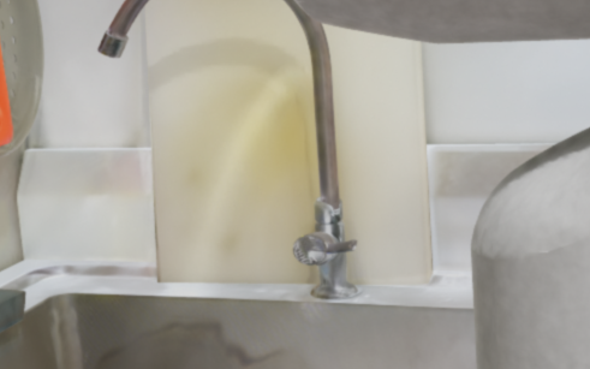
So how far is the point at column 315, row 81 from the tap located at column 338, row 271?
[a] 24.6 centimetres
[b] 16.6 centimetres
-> b
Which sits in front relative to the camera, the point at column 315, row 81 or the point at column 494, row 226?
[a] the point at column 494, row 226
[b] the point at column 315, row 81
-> a
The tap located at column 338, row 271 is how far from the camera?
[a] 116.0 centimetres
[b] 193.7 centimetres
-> a
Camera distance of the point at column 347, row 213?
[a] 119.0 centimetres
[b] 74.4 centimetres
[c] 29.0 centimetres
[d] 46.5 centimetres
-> a
